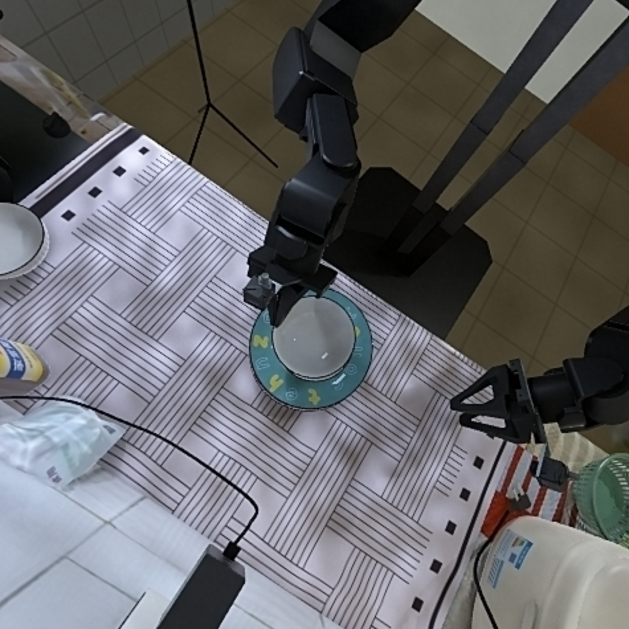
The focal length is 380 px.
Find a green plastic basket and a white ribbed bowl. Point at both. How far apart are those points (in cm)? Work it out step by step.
Green plastic basket: pixel (599, 483), depth ≈ 69.4 cm
White ribbed bowl: pixel (323, 330), depth ≈ 57.7 cm
Gap across the image ≈ 57.8 cm
Depth gap = 69.4 - 57.7 = 11.7 cm
Total distance = √(gap across the image² + depth gap²) = √(57.8² + 11.7²) = 59.0 cm
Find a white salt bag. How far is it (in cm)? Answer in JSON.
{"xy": [47, 446], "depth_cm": 43.0}
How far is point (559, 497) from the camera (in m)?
0.672
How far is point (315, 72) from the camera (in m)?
0.508
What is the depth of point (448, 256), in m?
1.428
